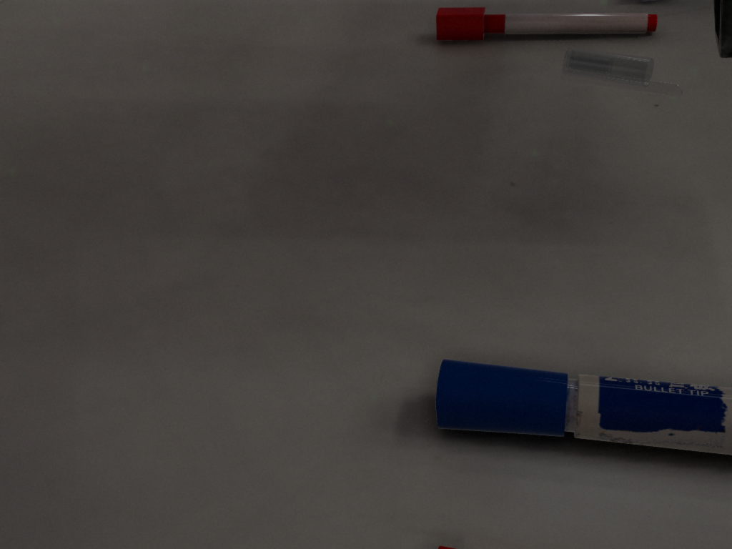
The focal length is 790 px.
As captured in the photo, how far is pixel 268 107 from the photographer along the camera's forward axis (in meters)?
0.361

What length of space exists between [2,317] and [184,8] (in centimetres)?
29.2

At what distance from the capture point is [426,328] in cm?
23.0

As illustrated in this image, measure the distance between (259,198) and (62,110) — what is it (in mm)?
144

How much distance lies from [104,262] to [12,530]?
108 millimetres

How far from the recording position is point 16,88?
410mm

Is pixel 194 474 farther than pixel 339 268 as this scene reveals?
No

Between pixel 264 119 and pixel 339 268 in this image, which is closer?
pixel 339 268

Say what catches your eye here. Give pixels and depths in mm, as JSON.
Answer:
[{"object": "red pen cap", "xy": [463, 19], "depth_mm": 393}, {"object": "blue pen cap", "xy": [523, 391], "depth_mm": 186}, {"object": "white pen", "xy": [637, 23], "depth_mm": 379}]

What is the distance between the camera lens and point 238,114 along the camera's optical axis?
359 mm

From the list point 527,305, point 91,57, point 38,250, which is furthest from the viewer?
point 91,57

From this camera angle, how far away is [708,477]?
18.0 cm

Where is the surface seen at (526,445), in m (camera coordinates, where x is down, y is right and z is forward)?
(0.042, 0.039, 0.193)

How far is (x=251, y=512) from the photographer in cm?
18.5

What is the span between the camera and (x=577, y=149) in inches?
11.94

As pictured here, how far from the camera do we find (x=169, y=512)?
7.39 inches

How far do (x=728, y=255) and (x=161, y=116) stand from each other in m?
0.248

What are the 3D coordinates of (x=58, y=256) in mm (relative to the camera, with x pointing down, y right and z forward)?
(-6, -108, 280)
